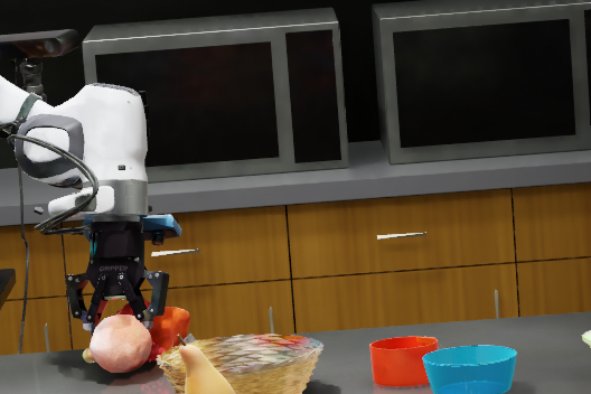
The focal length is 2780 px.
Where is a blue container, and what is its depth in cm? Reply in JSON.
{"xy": [467, 368], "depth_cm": 337.9}
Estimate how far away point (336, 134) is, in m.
5.61
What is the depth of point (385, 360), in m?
3.50
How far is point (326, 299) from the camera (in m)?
5.53
